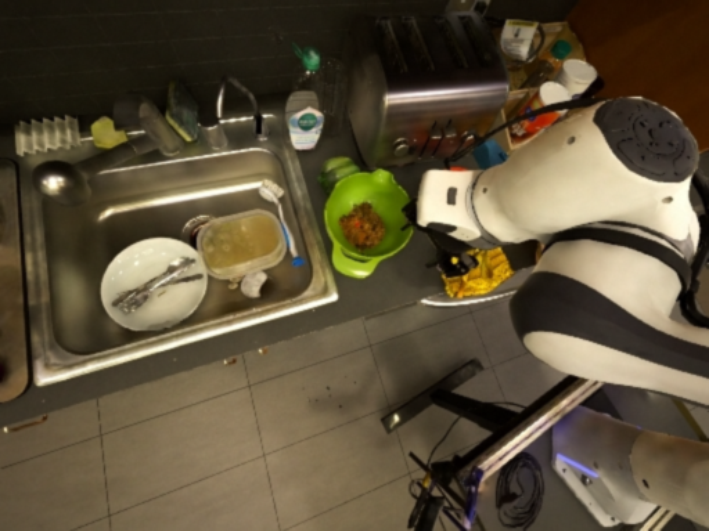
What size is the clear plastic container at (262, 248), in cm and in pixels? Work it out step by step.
Physical size ≈ 20.2 cm
Endpoints: (198, 254), (283, 233)
Size in the image = √((283 - 198)² + (254 - 233)²) = 88 px
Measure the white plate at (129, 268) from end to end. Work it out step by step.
Physical size ≈ 22.0 cm
Endpoints: (134, 243), (172, 326)
Size in the image = √((172 - 134)² + (326 - 243)²) = 91 px
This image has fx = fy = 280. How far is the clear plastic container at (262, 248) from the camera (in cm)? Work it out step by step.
Distance from the camera = focal length × physical size / size in the image = 280 × 20.2 / 88 = 64.3 cm
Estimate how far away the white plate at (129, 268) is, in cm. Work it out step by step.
Distance from the camera = focal length × physical size / size in the image = 280 × 22.0 / 91 = 67.7 cm
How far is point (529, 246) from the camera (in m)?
0.717
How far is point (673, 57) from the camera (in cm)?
59.5
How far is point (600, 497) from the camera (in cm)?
54.9
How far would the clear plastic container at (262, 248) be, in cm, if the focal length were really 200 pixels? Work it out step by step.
Distance from the camera = focal length × physical size / size in the image = 200 × 20.2 / 88 = 45.9 cm
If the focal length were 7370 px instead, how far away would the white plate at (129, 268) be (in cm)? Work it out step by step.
Distance from the camera = focal length × physical size / size in the image = 7370 × 22.0 / 91 = 1781.8 cm
